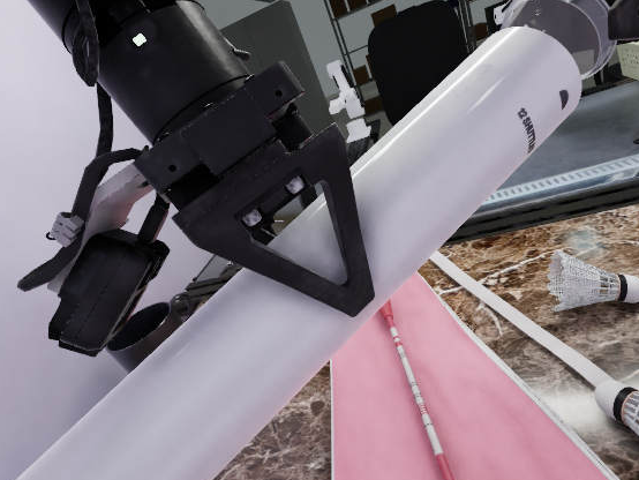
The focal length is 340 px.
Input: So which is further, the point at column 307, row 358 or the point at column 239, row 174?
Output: That would be the point at column 307, row 358.
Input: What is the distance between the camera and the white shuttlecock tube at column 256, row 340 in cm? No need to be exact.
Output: The depth is 15 centimetres.
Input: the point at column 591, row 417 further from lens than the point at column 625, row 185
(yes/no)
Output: No
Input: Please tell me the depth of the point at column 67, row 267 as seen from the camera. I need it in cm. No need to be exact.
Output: Roughly 15 centimetres.
